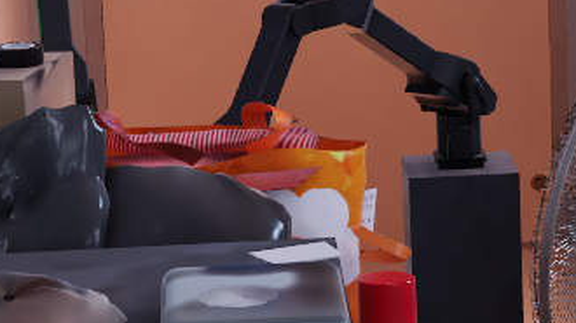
Operator: Is point (280,231) at a shallower depth than point (301,7)? Return a boolean.
Robot: true
Operator: How far away from the viewer does the black tape roll at (32,49) sit? [m] Digits only.
Robot: 3.43
Operator: Could you figure out which of point (4,213) and point (372,16) is farther away?
Robot: point (372,16)
Operator: Quick check: how far is the black tape roll at (32,49) from point (372,16)? [m] Digits only.
Robot: 0.61
Operator: Quick one: depth of point (512,219)? [m] Digits only.
Robot: 4.05
